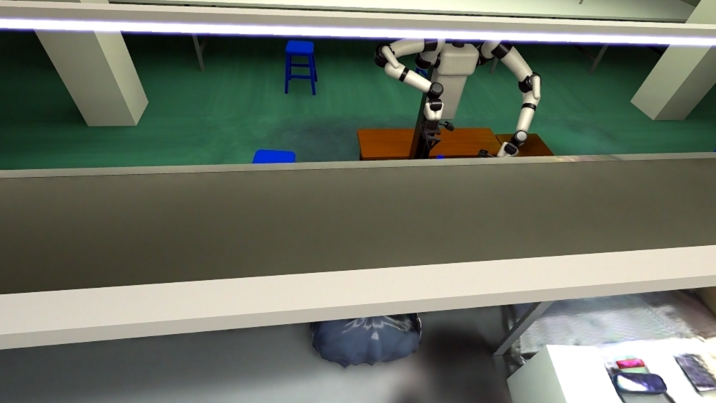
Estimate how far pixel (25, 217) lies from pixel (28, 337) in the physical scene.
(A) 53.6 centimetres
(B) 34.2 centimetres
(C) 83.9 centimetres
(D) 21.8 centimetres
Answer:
(C) 83.9 centimetres
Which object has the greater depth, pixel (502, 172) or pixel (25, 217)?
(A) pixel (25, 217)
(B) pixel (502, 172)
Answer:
(B) pixel (502, 172)
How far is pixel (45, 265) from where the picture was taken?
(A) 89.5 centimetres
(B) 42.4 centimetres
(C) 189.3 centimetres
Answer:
(A) 89.5 centimetres
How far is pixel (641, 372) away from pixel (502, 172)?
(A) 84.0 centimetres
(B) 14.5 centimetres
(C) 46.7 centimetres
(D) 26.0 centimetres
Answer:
(A) 84.0 centimetres
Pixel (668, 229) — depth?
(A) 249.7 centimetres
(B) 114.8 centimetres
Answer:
(B) 114.8 centimetres
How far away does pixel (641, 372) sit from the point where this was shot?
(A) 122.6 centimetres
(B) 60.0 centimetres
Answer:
(A) 122.6 centimetres
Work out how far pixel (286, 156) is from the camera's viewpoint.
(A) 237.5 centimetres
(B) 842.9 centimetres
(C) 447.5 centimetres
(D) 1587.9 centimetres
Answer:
(A) 237.5 centimetres
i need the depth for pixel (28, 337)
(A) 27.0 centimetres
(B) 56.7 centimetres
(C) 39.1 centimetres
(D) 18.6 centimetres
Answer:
(C) 39.1 centimetres
